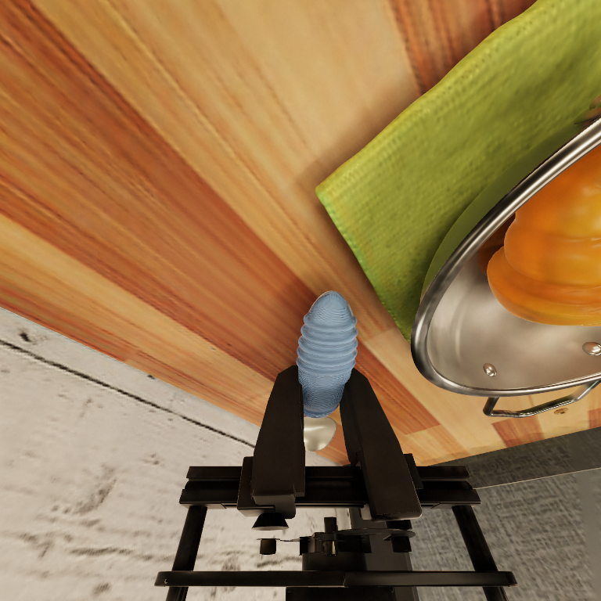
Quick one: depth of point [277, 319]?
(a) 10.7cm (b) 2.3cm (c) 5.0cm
(a)

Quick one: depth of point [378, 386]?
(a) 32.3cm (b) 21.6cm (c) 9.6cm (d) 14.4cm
(d)

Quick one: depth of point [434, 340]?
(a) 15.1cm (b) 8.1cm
(b)

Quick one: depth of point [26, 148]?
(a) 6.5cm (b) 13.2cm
(a)

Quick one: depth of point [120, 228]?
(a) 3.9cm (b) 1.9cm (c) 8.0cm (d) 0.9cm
(c)

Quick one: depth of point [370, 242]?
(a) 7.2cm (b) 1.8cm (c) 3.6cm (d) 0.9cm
(a)

